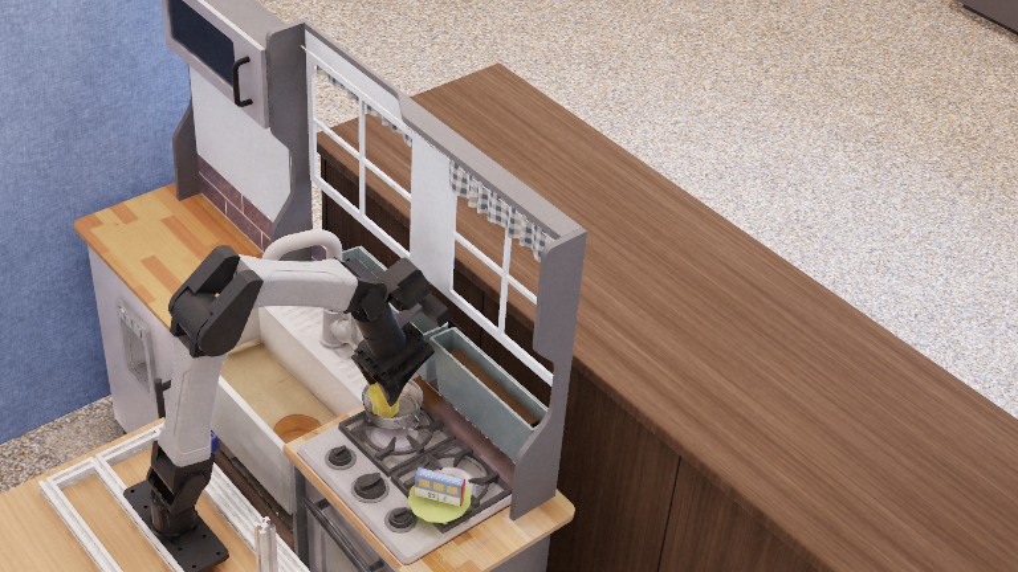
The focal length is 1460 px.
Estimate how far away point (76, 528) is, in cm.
213.6
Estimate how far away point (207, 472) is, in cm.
208.8
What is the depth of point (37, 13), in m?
2.473
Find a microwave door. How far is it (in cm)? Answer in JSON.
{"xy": [245, 74], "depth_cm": 236.3}
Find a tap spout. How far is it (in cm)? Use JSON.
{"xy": [329, 242], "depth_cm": 235.5}
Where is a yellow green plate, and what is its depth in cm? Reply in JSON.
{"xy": [448, 513], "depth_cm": 218.1}
